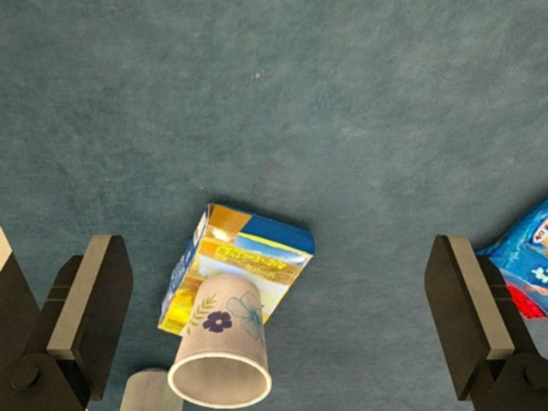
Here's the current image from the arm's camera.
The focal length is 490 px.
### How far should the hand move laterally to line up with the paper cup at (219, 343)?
The left/right displacement of the paper cup at (219, 343) relative to the tool tip is 3.9 centimetres to the left.

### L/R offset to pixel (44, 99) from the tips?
Measured left/right from the fingertips, pixel (44, 99) sits 15.6 centimetres to the left.

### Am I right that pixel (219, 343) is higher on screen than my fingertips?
No.

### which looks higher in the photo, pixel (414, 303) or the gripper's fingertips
In the photo, the gripper's fingertips appear higher than pixel (414, 303).

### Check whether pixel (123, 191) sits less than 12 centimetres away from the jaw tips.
no

